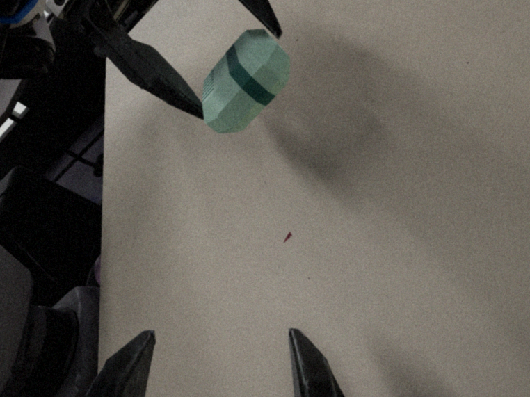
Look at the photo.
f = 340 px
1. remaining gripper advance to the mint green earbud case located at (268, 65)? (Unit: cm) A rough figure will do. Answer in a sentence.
The mint green earbud case located at (268, 65) lies ahead of the gripper tips, along the gripper axis, by 6 centimetres.
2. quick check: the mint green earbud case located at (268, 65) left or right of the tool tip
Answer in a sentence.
To center on the mint green earbud case located at (268, 65), the arm must translate right.
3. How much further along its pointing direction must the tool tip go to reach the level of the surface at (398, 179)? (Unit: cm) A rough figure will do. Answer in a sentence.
In the gripper's forward direction, the gap from the tips to the surface at (398, 179) measures 7 centimetres.
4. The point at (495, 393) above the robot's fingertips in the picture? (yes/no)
No.
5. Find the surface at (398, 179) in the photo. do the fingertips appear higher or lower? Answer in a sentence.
The fingertips are lower in the photo.
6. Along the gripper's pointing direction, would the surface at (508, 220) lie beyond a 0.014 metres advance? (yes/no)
yes
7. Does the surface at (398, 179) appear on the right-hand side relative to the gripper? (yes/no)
yes
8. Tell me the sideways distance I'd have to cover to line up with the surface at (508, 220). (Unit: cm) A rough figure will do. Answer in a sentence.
The side offset from the fingertips to the surface at (508, 220) works out to 11 centimetres right.
